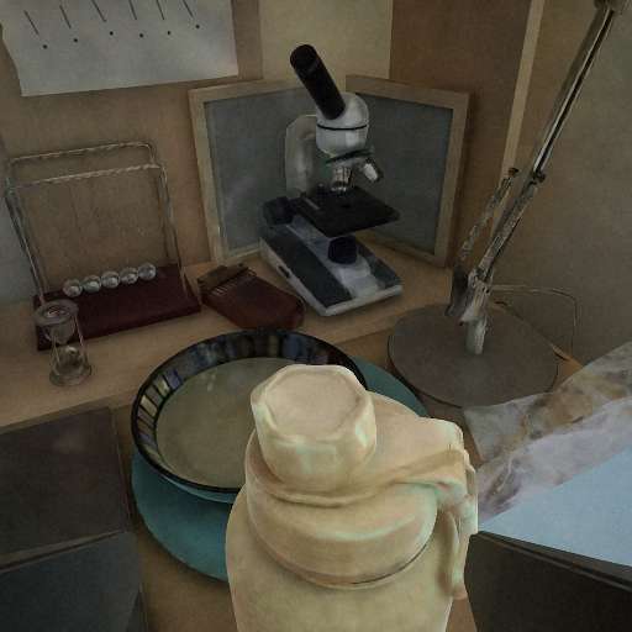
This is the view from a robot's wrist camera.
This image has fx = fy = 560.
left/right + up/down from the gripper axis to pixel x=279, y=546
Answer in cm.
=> left 0.9, down 6.4
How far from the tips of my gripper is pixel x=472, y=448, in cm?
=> 44.0
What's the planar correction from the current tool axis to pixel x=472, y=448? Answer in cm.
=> right 14.5, down 25.3
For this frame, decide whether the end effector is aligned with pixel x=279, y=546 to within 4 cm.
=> No
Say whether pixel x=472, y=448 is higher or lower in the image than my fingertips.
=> Higher
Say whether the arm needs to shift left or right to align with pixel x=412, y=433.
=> right
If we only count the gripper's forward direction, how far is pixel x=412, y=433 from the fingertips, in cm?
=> 8.2
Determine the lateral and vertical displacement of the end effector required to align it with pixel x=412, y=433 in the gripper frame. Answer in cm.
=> right 3.6, down 3.9
